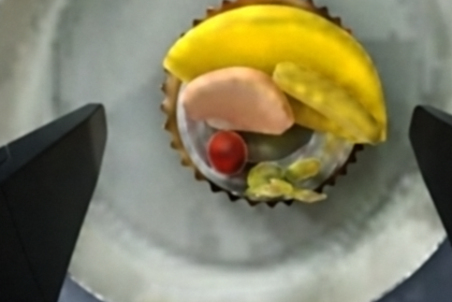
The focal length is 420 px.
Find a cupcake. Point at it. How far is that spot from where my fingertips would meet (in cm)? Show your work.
Where the fingertips would meet: at (264, 123), depth ≈ 11.4 cm
Cupcake: at (303, 94), depth ≈ 9.7 cm
Ahead = object depth − fingertip depth = 9.7 − 11.4 = -1.7 cm
Right of the fingertips ≈ 0.7 cm
Down from the fingertips ≈ -0.8 cm
Distance = √(ahead² + right² + down²) = √((-1.7)² + 0.7² + (-0.8)²) = 2.0 cm
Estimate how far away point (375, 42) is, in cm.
16.3
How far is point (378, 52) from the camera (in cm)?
16.3
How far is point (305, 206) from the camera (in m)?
0.17
